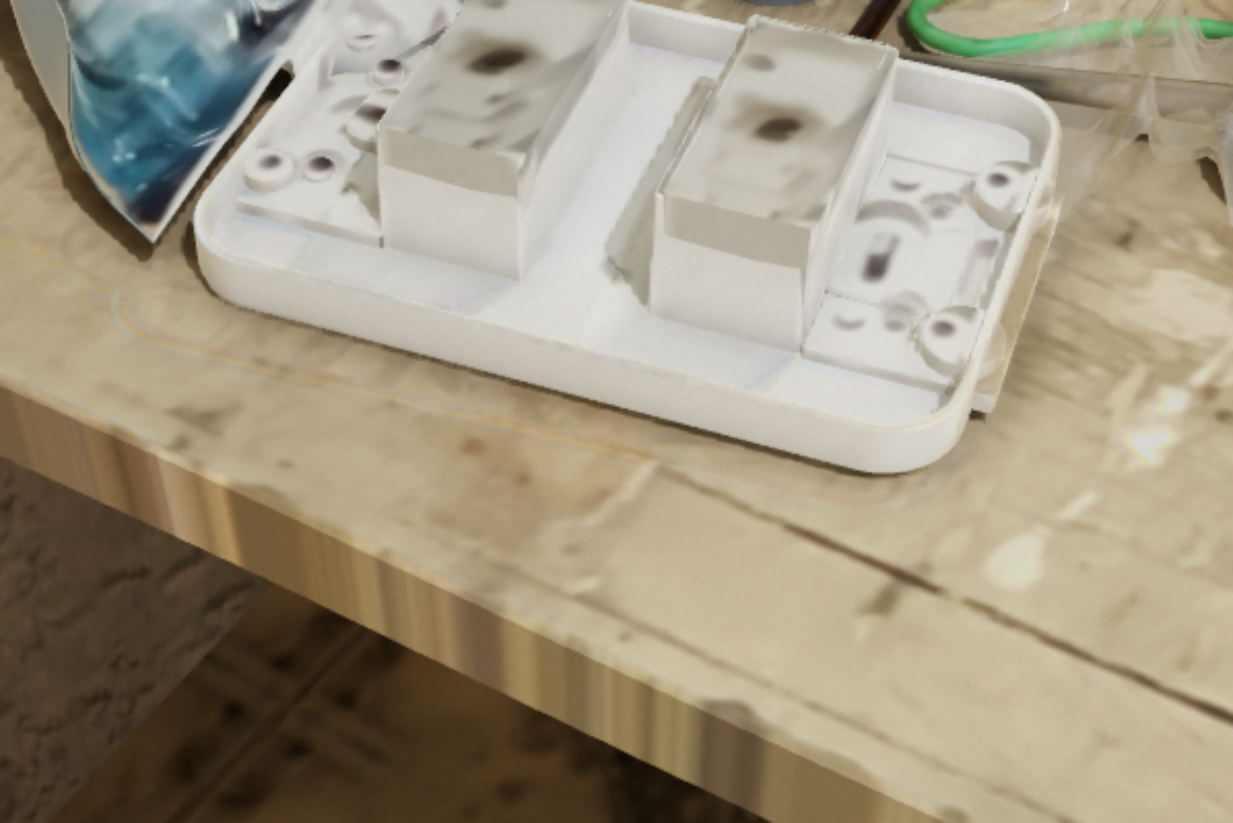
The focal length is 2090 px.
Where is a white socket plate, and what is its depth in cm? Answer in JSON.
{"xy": [831, 168], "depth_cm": 30.2}
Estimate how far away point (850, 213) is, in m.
0.317
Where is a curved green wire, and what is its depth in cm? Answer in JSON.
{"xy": [926, 36], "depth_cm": 36.1}
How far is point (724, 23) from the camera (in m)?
0.348
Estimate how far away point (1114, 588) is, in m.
0.284
